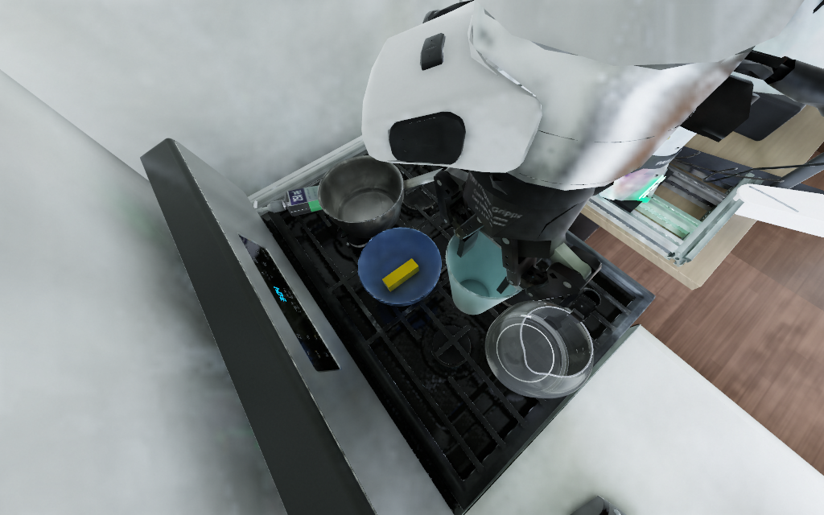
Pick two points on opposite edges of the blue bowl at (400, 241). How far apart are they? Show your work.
True size ≈ 16.9 cm
Opposite edges: (362, 248), (436, 284)
Size in pixels = √((436 − 362)² + (284 − 248)²) = 82 px
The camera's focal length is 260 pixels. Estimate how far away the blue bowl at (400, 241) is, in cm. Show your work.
Depth = focal length × true size / size in pixels = 260 × 16.9 / 82 = 53.6 cm
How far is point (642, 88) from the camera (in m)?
0.07
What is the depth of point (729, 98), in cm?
12.0
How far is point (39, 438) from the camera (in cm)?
17.0
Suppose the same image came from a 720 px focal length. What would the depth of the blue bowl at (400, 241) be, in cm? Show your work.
Depth = focal length × true size / size in pixels = 720 × 16.9 / 82 = 148.4 cm
